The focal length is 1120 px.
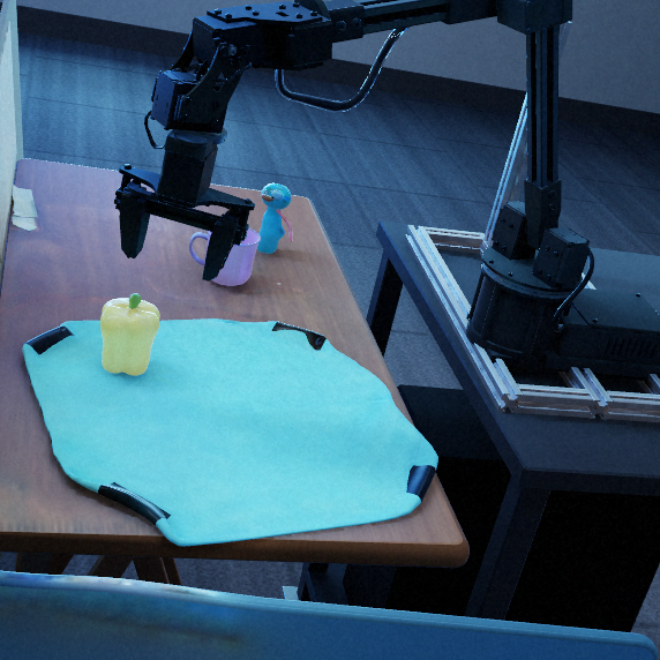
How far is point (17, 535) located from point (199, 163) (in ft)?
0.895

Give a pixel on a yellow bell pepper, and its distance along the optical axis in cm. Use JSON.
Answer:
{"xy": [121, 343], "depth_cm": 87.7}

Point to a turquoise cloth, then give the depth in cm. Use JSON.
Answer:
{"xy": [203, 425], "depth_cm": 85.5}

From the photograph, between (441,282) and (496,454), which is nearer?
(441,282)

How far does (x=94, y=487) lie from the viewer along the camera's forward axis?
29.42 inches

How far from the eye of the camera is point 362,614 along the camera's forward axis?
2.319ft

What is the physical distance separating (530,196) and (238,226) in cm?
33.5

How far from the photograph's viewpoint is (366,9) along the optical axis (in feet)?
2.687

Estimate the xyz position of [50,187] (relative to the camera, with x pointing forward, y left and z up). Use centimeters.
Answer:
(120.9, 30.1, 15.3)

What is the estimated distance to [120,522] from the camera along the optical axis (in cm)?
73.5

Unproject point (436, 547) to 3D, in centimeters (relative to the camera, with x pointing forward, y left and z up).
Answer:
(78.5, -7.5, -15.2)

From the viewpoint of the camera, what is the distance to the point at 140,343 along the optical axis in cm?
87.8

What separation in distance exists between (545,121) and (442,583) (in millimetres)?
654

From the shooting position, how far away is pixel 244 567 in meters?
1.808

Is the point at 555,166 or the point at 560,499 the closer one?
the point at 555,166

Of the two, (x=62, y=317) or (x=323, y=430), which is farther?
(x=62, y=317)

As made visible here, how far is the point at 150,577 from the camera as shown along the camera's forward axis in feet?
4.442

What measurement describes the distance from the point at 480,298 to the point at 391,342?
61.24 inches

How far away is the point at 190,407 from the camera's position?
0.873 m
